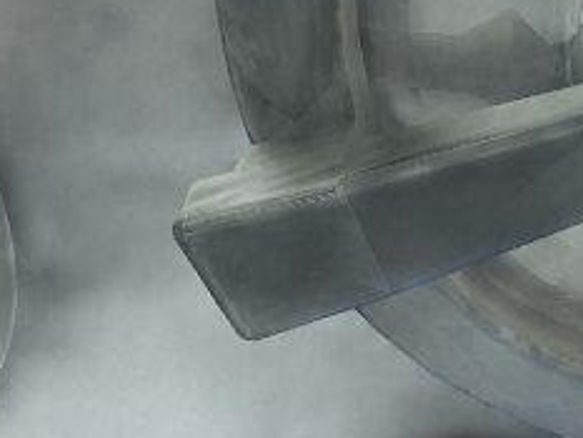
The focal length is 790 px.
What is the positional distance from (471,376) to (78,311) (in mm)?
61

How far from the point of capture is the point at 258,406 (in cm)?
13.7

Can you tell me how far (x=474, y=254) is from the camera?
0.08 m

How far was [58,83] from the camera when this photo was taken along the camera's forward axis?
11.2 cm

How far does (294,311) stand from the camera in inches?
3.53

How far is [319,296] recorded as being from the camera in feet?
0.29

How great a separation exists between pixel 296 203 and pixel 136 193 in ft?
0.14

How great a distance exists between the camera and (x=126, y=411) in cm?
14.3

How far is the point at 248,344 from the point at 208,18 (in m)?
0.05

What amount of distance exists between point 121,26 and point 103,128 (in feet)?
0.05

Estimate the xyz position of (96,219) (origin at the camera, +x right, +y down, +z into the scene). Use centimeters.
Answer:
(-2.6, 0.0, 12.3)

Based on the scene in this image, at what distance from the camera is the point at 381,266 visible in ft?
0.28

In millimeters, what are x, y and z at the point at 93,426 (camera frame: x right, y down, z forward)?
(-32, 36, 146)

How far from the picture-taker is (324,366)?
0.13m

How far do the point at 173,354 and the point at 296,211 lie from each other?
5.9 centimetres

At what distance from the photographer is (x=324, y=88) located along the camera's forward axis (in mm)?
91

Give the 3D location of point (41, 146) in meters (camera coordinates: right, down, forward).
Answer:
(-0.032, -0.009, 0.118)
